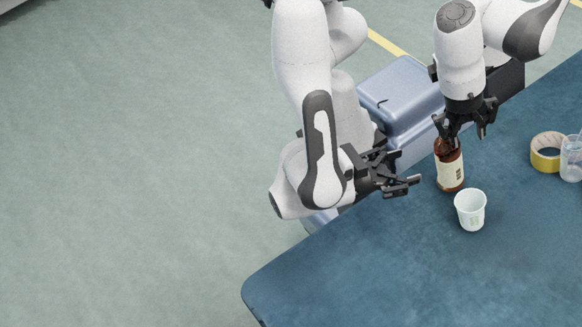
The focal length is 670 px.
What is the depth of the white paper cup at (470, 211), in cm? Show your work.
True span ~ 10.2 cm
Opposite edges: (470, 187), (470, 230)
Span in pixels = 230 - 187 = 43 px
Depth = focal length * true span / span in pixels = 670 * 10.2 / 43 = 158.9 cm
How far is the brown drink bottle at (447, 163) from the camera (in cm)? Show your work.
True span ~ 6.1 cm
Opposite edges: (436, 165), (462, 162)
Span in pixels = sqrt((462 - 436)**2 + (165 - 162)**2) = 26 px
Depth = focal length * true span / span in pixels = 670 * 6.1 / 26 = 157.2 cm
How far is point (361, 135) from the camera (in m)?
1.745
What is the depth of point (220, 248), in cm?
266.9
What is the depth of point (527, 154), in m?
1.676
